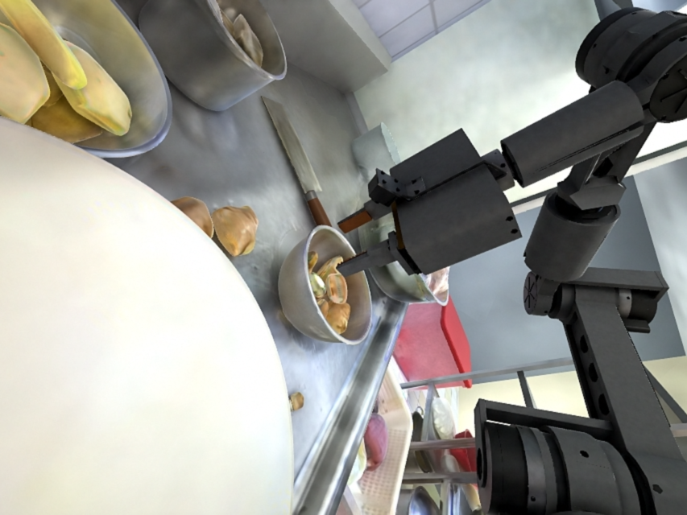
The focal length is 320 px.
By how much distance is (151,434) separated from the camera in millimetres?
178

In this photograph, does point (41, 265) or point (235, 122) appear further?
point (235, 122)

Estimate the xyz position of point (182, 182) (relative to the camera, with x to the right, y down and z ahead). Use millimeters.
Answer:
(-185, -86, 358)

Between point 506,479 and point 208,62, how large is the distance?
1.767 ft

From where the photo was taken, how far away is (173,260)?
0.225 metres

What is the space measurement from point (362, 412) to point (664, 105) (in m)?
0.477

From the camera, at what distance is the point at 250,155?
1.624ft

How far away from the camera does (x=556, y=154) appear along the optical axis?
0.254 metres

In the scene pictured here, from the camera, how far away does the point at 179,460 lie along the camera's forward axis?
7.33 inches

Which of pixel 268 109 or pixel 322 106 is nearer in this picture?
pixel 268 109

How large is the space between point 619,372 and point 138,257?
0.486m

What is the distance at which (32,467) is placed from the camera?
5.26 inches

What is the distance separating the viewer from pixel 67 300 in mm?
163

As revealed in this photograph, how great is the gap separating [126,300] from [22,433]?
0.075 metres

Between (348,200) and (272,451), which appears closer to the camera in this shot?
(272,451)

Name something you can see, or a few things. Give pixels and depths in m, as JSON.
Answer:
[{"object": "steel cleaver", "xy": [291, 143], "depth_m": 0.617}, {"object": "peeled yellow ginger chunk", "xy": [47, 39], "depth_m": 0.205}]

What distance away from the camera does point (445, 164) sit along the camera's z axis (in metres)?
0.299

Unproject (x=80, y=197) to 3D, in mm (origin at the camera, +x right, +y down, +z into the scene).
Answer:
(-156, -36, 184)
